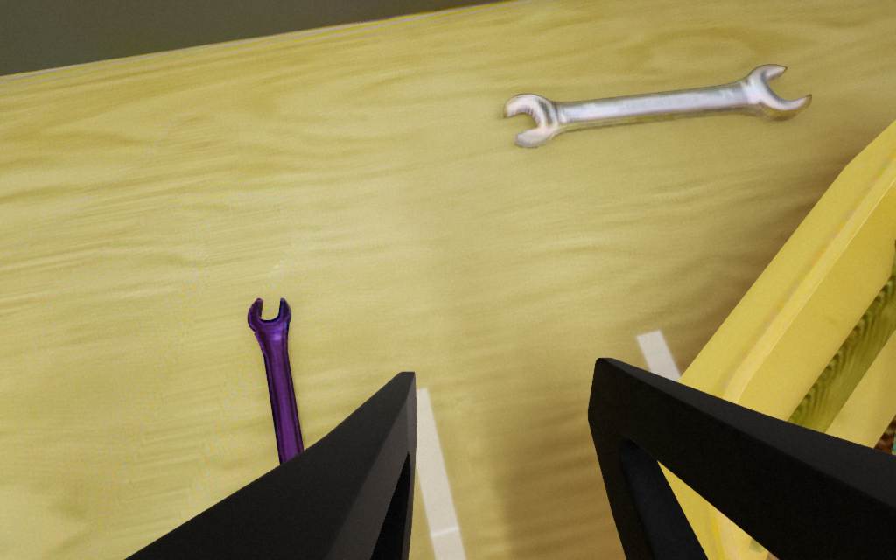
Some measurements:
up/down in my cam frame to face the silver wrench at pixel (548, 121)
A. up B. down

A. up

Fingertips: closer than 20 cm to the purple wrench at pixel (277, 375)?
A. No B. Yes

B. Yes

Where is the surface at (184, 22) vertically relative to where my hand is pointing, in the wrist camera image?
A. 9.6 cm down B. 9.6 cm up

B. 9.6 cm up

